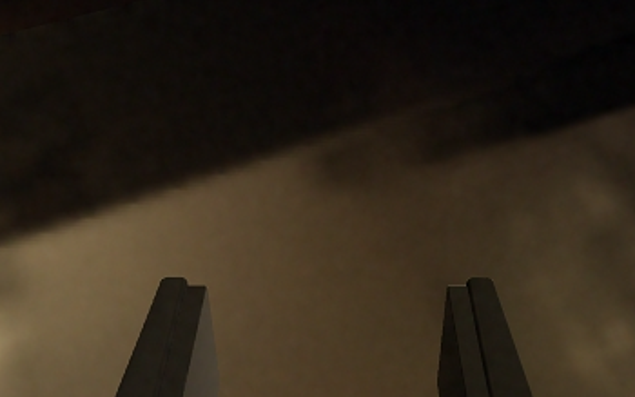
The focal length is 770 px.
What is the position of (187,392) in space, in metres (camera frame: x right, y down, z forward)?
(-0.018, 0.026, 0.104)

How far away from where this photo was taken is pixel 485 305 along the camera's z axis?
11.3cm

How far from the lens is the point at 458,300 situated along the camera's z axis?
0.12 meters

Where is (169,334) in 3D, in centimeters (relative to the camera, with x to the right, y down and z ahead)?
(-2.1, 1.9, 10.9)

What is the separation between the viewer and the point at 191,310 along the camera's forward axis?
0.375 ft

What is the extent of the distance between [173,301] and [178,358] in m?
0.01

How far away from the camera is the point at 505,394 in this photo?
9.9 centimetres

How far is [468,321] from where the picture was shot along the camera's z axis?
0.364ft

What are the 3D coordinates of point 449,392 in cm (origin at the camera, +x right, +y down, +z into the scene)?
(2.0, 3.0, 11.6)

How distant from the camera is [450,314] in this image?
11.4 centimetres

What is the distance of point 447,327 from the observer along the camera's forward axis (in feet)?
0.39

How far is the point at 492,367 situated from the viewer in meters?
0.10

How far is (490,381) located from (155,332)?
0.05 meters

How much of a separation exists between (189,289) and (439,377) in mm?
44

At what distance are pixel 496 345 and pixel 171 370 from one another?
4.5 cm

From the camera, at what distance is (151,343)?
108mm

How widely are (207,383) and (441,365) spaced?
3.8 cm
